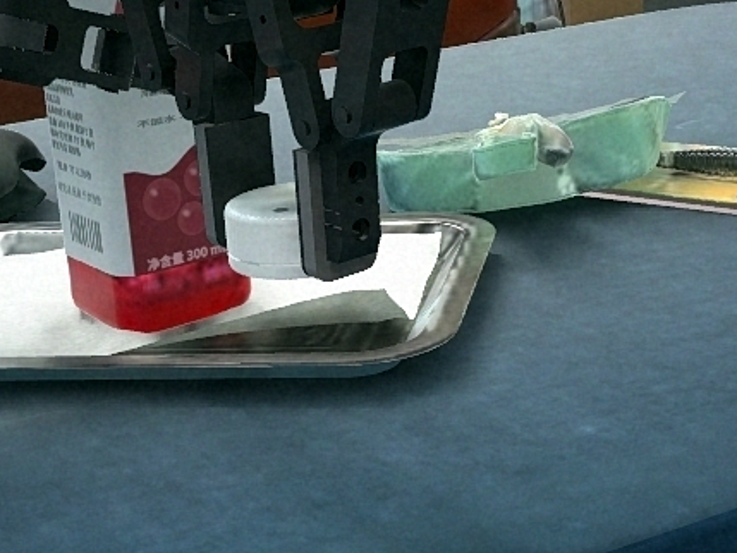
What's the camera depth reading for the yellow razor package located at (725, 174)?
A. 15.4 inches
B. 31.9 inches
B
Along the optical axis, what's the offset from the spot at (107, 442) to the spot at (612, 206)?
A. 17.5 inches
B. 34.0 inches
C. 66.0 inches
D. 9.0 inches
D
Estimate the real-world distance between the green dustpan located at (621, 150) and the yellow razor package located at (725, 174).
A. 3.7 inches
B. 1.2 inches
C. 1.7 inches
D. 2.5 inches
D
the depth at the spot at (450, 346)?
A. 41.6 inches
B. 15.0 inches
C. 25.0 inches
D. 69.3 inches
C
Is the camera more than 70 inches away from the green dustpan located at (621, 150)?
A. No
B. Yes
A
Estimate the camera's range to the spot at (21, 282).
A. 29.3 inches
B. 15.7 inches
A
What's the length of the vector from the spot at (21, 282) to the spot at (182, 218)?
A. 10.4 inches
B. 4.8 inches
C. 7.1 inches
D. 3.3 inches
B
